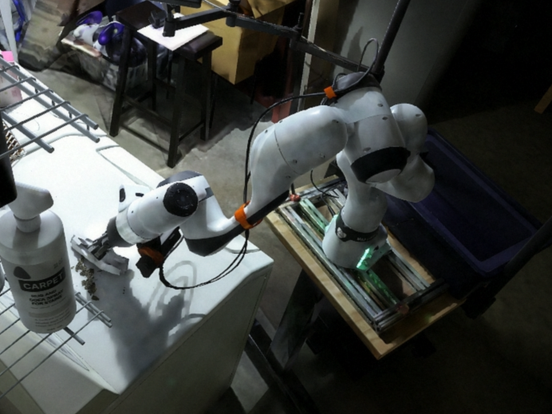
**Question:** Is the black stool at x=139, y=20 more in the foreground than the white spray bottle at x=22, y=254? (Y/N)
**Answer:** N

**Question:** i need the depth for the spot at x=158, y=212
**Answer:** about 94 centimeters

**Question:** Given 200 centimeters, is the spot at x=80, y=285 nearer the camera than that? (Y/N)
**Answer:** Y

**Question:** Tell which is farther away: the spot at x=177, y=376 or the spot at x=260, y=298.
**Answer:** the spot at x=260, y=298

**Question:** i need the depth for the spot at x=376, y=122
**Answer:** about 91 centimeters

